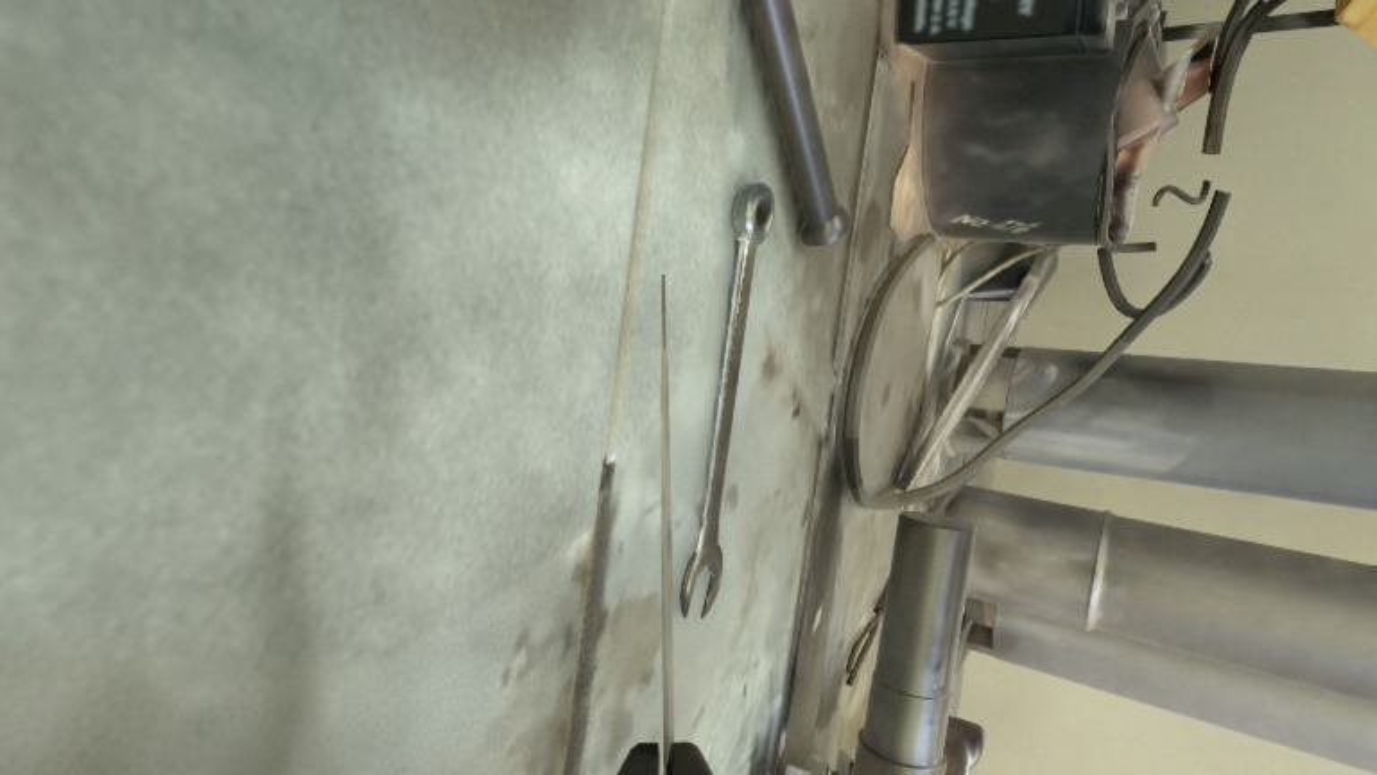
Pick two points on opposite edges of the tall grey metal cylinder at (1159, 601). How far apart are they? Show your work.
True size ≈ 8.6 cm
Edges: (1149, 643), (1179, 527)
Size in pixels = √((1179 - 1149)² + (643 - 527)²) = 120 px
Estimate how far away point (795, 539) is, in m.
0.402
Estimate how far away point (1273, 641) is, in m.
0.524
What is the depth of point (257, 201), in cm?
14.6
